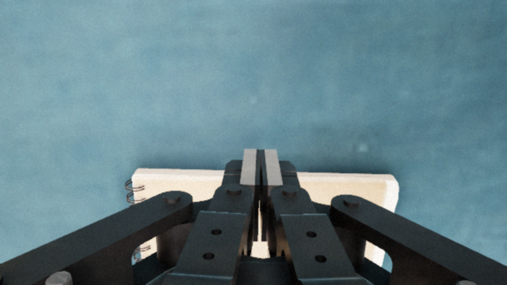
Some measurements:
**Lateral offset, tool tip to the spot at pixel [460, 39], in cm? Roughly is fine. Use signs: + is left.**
-10

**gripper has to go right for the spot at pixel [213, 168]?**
No.

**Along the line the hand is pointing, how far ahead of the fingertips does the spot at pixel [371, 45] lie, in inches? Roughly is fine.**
2

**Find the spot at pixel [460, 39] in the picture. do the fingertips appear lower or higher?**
Lower.

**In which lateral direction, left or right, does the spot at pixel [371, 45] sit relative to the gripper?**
right

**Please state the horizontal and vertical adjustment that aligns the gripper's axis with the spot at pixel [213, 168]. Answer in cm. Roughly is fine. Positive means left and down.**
3, 2

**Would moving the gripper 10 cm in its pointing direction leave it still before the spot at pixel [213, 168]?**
No.

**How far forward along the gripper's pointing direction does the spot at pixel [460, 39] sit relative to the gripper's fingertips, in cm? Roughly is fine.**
6

